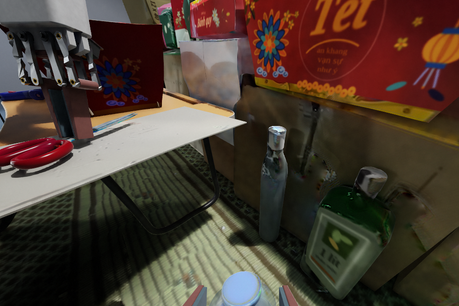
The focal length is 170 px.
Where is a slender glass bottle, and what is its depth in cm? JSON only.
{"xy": [270, 185], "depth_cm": 32.9}
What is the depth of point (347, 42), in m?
0.221
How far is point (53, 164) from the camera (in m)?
0.209
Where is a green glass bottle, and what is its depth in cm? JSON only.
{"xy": [342, 260], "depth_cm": 28.5}
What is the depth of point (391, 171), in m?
0.256
